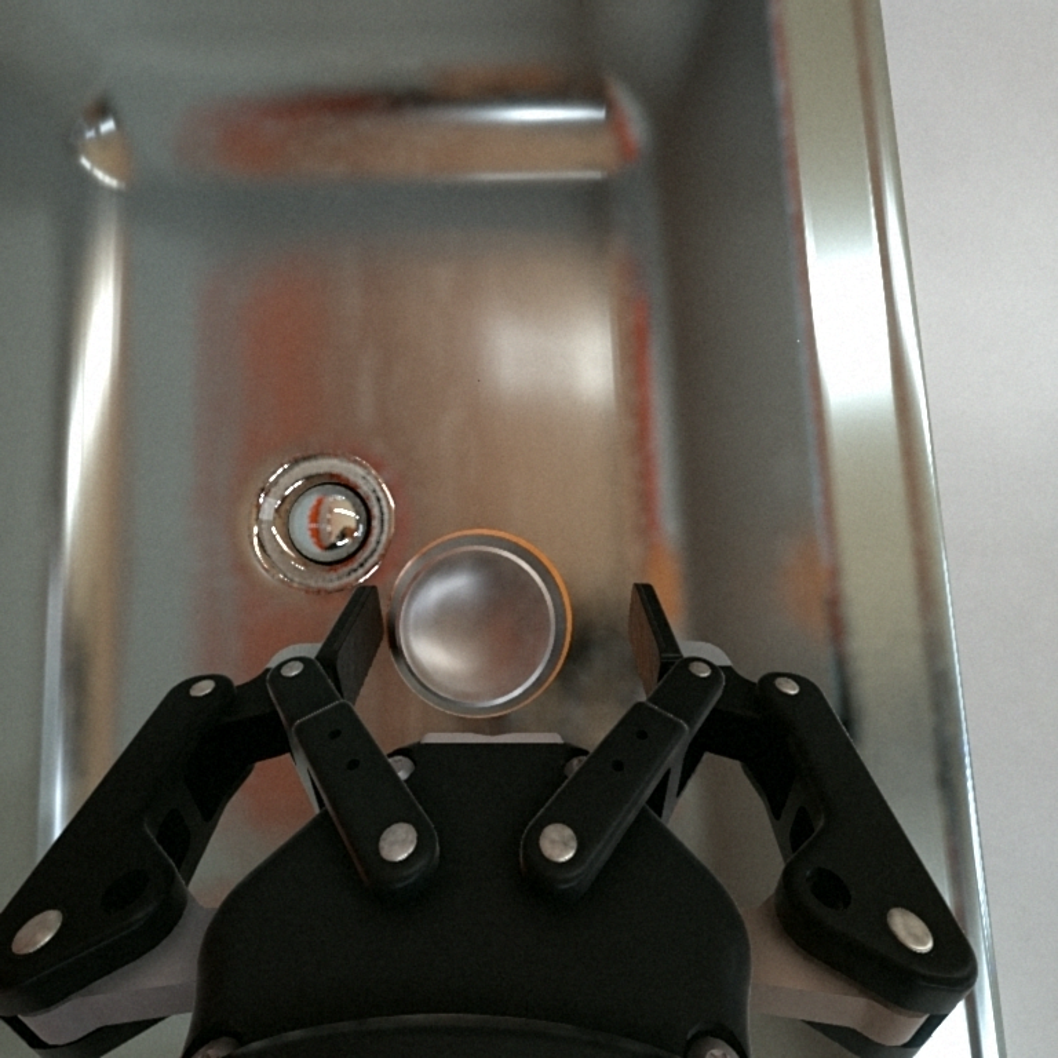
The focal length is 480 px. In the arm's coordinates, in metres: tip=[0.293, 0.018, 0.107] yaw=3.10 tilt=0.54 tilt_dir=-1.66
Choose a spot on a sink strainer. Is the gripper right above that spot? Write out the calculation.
Sink strainer: at (342, 518)
Going straight down, the gripper lands at: (509, 583)
Offset right in the image ≈ -0.085 m
Offset up in the image ≈ 0.032 m
Image right, in the arm's axes = (cos(yaw), sin(yaw)) = (cos(3.10), sin(3.10)) = (-0.999, 0.042)
Image up, in the arm's axes = (-sin(yaw), cos(yaw)) = (-0.042, -0.999)
Move = offset right × image right + offset up × image up = -0.085 × (-0.999, 0.042) + 0.032 × (-0.042, -0.999) = (0.084, -0.036) m
Target = tip + move = (0.293, 0.018) + (0.084, -0.036) = (0.377, -0.018) m
Length of the move = √(0.084² + (-0.036)²) = 0.091 m
Lined up (within 0.02 m)? 0.091 ≥ 0.02, so no
